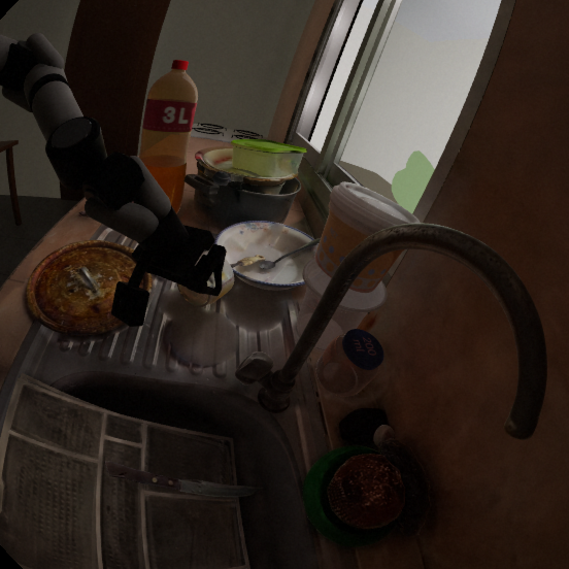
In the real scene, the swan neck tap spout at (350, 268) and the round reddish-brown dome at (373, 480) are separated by 21.5 centimeters, point to point.
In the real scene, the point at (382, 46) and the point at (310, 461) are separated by 105.1 centimeters, point to point.
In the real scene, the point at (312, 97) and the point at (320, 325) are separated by 139.4 centimeters, point to point.
